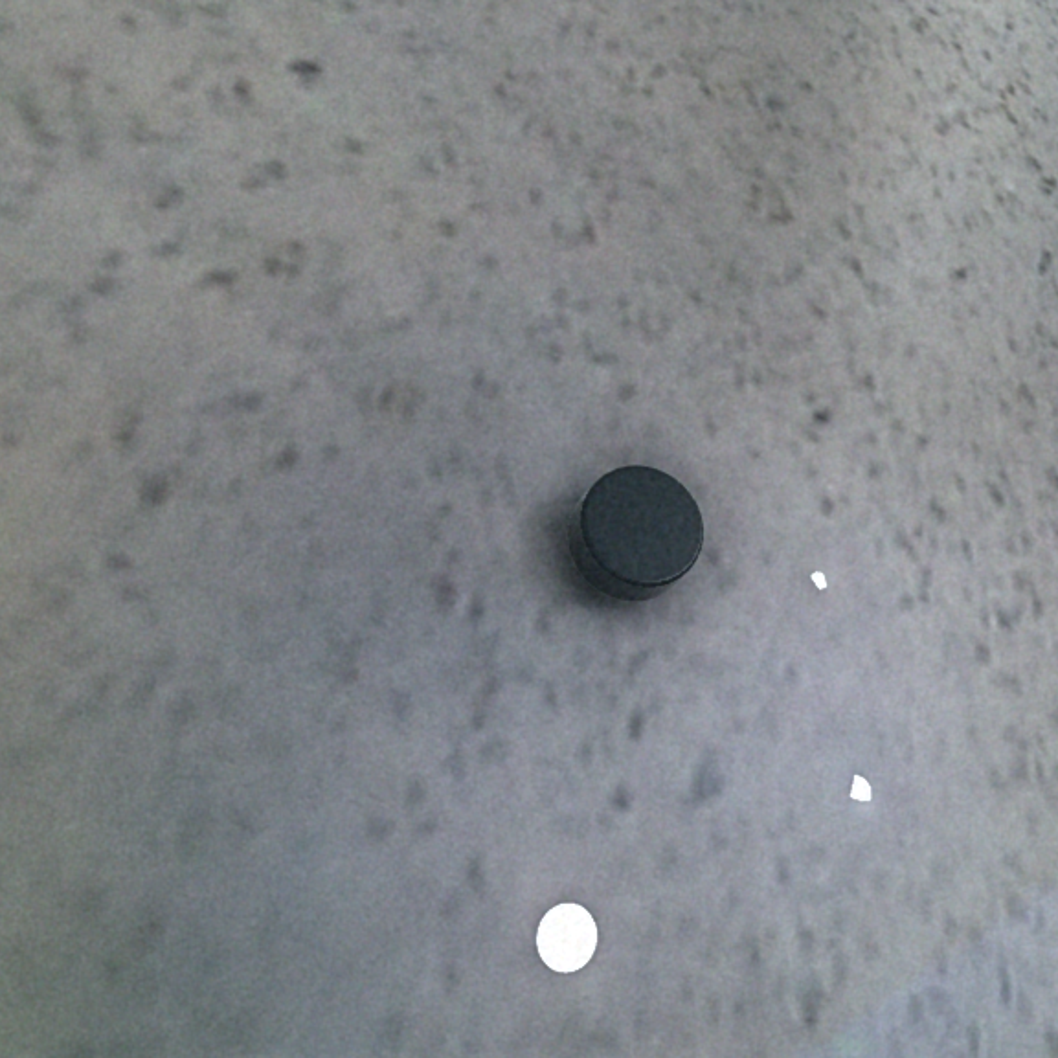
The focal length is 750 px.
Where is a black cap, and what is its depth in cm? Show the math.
Pixel: (638, 509)
Endpoints: (586, 582), (683, 486)
Size in pixels = sqrt((683 - 586)^2 + (582 - 486)^2) = 136 px
True size: about 1.5 cm
Depth = focal length * true size / size in pixels = 750 * 1.5 / 136 = 8.3 cm
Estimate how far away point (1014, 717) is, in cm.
9.5
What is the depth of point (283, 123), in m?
0.097
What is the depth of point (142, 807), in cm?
6.9
